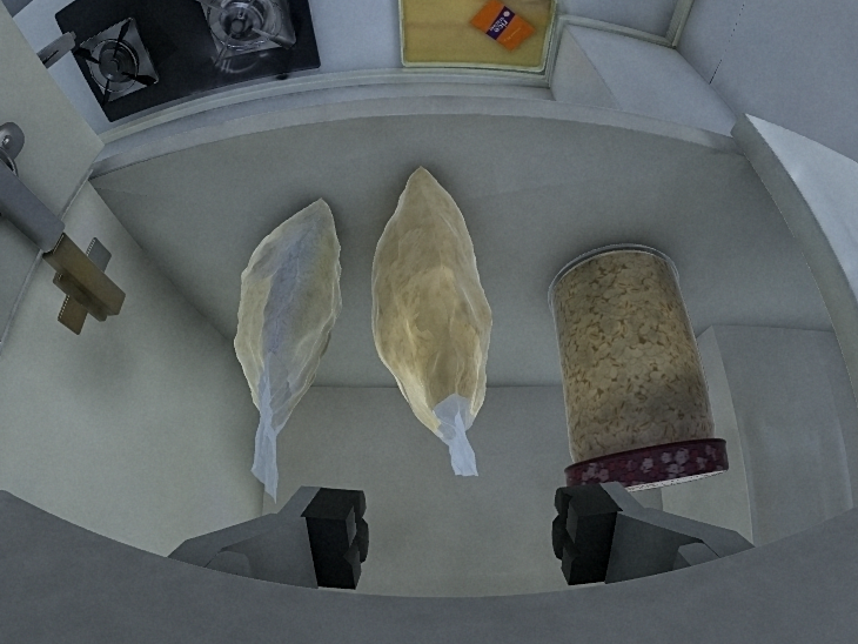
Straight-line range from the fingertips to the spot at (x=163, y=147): twenty-two centimetres.
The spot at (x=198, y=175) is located twenty-one centimetres from the end effector's fingertips.
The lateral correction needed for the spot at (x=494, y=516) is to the right.
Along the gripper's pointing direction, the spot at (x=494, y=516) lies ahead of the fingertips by thirty-one centimetres.
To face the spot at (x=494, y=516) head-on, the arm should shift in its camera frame down.
